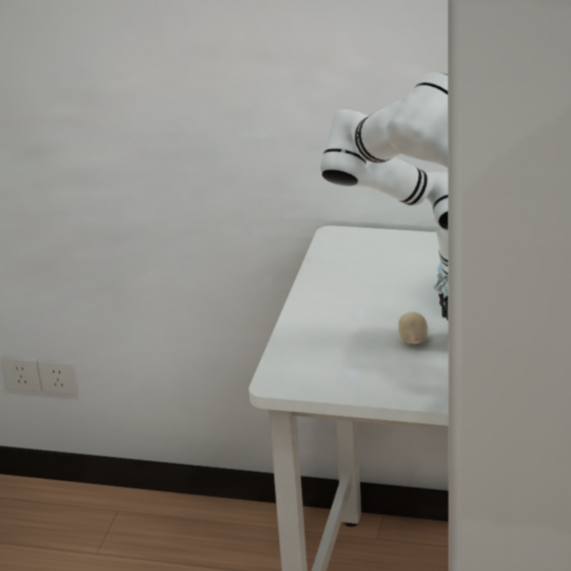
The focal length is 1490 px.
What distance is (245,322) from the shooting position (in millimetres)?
3217

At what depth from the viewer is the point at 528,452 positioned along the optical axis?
197.9 cm

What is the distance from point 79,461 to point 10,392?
0.763 feet

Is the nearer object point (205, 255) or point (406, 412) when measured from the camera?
point (406, 412)

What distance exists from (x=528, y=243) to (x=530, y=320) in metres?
0.112

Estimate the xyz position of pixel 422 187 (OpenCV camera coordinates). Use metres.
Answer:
(0.213, -0.152, 2.316)

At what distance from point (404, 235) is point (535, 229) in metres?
1.189

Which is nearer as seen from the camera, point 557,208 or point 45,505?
point 557,208

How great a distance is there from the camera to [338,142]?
225.2 cm

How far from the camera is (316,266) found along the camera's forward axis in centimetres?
290.5

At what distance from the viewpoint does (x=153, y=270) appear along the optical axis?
320.1 cm

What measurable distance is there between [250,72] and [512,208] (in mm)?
1202

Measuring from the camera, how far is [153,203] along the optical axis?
3111mm

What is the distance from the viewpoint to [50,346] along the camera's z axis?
3376 mm

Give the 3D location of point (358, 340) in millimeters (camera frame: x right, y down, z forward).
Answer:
(130, 98, 2678)

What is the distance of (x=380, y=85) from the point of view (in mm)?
2852

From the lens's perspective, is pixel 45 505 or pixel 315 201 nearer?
pixel 315 201
